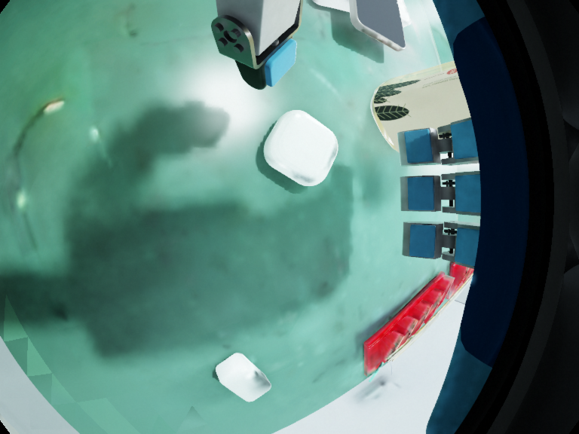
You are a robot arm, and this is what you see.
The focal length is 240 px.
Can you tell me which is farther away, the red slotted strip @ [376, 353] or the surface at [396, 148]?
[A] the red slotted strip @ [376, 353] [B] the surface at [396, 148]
[A]
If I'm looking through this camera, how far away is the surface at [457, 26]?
0.9 cm
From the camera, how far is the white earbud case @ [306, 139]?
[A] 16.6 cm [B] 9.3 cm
[A]
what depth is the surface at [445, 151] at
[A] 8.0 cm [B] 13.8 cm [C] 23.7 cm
[B]
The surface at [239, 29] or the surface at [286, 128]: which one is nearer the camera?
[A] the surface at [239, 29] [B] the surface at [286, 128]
[A]
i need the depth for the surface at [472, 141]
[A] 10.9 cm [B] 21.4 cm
[A]
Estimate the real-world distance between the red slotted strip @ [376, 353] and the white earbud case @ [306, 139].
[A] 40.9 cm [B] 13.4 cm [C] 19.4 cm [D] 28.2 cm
[D]
